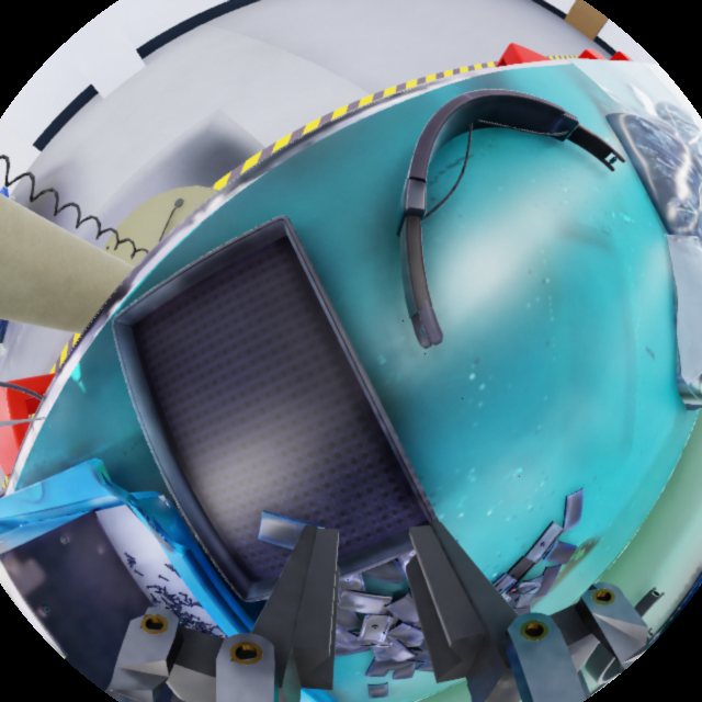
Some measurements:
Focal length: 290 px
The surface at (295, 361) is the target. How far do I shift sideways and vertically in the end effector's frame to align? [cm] To line the gripper up with the surface at (295, 361) in its own frame, it should move 3.1 centimeters to the left and 7.1 centimeters up.
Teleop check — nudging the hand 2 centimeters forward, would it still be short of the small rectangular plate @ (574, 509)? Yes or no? Yes.
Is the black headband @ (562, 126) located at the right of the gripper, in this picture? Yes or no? Yes.
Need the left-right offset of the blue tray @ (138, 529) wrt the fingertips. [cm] About 13.2 centimeters to the left, I think.
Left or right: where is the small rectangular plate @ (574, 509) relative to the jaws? Going by the photo, right.
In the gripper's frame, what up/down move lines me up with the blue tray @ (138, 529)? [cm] For the arm to point straight at the blue tray @ (138, 529), its up/down shift in the gripper frame is 2.9 centimeters down.
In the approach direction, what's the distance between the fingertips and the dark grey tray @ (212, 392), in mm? Around 23 millimeters forward.
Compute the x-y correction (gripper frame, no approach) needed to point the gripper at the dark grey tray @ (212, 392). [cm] Aligning the claw with the dark grey tray @ (212, 392) in the end effector's frame takes 6.8 centimeters to the left and 5.7 centimeters up.
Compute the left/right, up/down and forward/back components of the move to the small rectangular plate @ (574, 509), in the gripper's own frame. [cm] It's 12.9 centimeters to the right, 2.2 centimeters down and 3.6 centimeters forward in the gripper's frame.
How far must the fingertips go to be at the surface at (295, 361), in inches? Approximately 3.2 inches.
